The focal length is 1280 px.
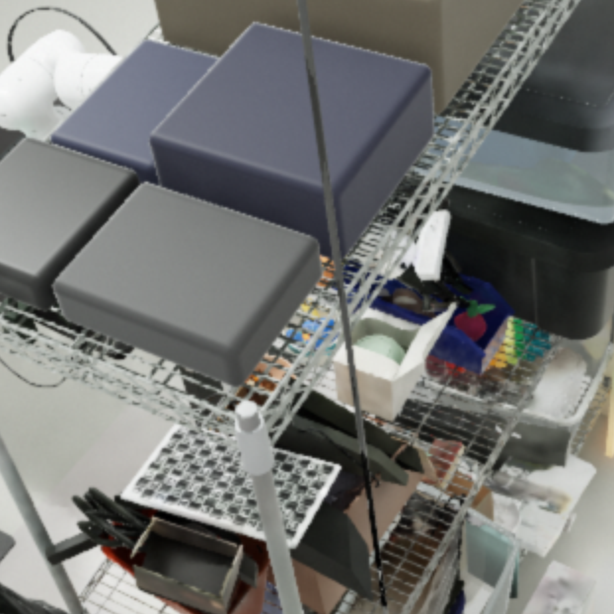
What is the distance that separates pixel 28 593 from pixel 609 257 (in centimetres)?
168.2

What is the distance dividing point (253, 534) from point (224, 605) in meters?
0.125

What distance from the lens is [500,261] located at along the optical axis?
8.076 feet

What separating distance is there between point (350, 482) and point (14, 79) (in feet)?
3.447

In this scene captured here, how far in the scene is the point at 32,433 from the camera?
3469 millimetres

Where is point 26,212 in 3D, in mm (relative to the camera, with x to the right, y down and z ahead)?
(-352, -119, 1603)

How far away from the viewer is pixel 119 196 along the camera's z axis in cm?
161.5

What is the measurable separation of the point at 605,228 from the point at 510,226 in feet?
0.544

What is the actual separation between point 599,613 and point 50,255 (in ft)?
6.117

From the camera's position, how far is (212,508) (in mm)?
1978

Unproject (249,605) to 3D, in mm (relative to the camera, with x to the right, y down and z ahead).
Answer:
(-94, 486, 2088)

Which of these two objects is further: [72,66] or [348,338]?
[72,66]

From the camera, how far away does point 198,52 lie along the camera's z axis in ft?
6.189

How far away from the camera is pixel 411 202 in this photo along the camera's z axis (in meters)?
1.616

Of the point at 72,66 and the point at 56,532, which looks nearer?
the point at 72,66

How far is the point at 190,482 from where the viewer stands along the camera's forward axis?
2026 millimetres

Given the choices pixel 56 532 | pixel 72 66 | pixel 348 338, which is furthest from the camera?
pixel 56 532

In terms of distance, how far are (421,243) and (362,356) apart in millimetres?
235

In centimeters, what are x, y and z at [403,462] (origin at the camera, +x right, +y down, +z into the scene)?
(16.1, 26.0, 214.4)

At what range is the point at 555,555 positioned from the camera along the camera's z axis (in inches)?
120.14

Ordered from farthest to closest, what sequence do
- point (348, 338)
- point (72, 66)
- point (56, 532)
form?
point (56, 532)
point (72, 66)
point (348, 338)

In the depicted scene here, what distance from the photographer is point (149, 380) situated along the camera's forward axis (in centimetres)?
148.3
